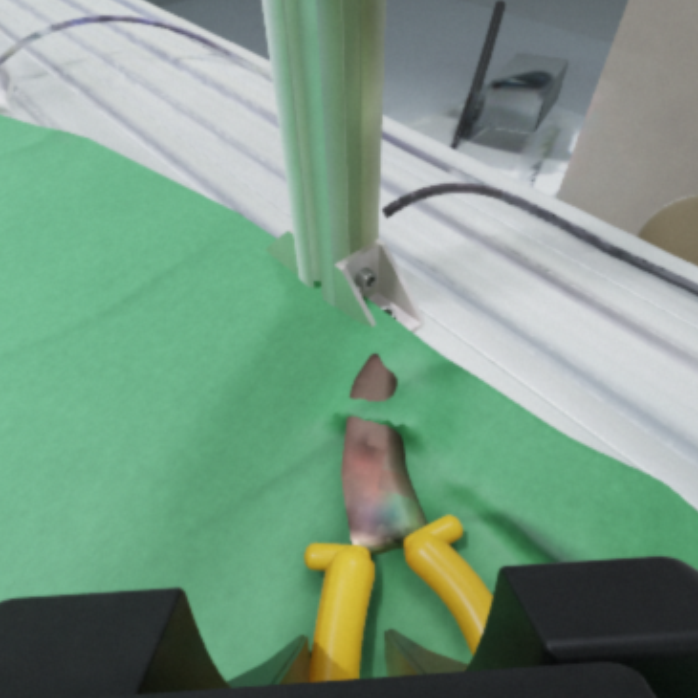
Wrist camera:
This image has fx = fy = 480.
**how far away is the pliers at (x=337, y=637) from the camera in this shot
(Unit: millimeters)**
That's 135 mm.

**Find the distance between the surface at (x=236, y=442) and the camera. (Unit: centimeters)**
Maybe 19.4 cm.

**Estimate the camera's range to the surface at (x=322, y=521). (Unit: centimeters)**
17.2 cm from the camera.

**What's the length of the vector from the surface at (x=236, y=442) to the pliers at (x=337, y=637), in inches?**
I'd say 3.4 in.

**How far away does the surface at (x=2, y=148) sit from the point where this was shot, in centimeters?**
35.6 cm, roughly.

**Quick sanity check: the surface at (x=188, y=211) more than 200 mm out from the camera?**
yes

